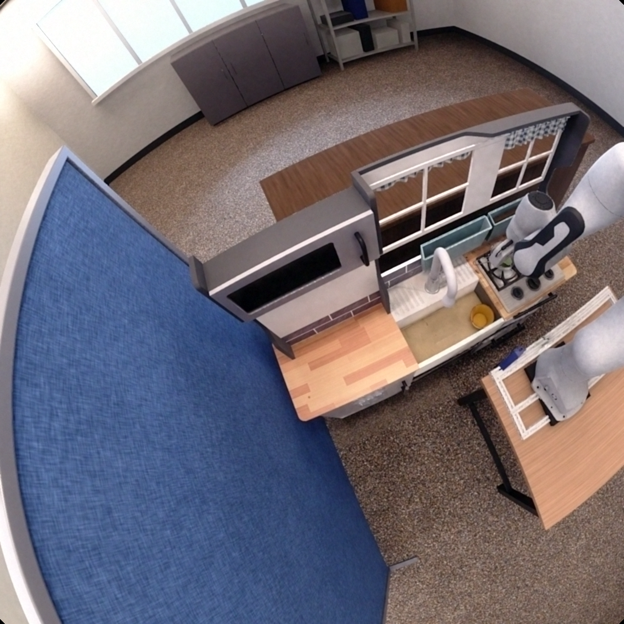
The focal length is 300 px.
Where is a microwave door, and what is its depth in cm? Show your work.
Position in the image: (331, 262)
Opposite edges: (223, 306), (376, 234)
Apparent size = √((376 − 223)² + (306 − 234)²) = 169 px
Real size ≈ 32.2 cm
Distance = focal length × real size ÷ apparent size = 300 × 32.2 ÷ 169 = 57.2 cm
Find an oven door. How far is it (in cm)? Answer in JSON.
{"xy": [504, 331], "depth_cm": 112.9}
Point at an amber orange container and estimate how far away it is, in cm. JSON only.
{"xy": [482, 317], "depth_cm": 91.9}
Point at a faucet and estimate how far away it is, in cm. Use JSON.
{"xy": [442, 255], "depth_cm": 68.7}
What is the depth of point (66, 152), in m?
0.341
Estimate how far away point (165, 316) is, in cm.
50.9
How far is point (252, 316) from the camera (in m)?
0.636
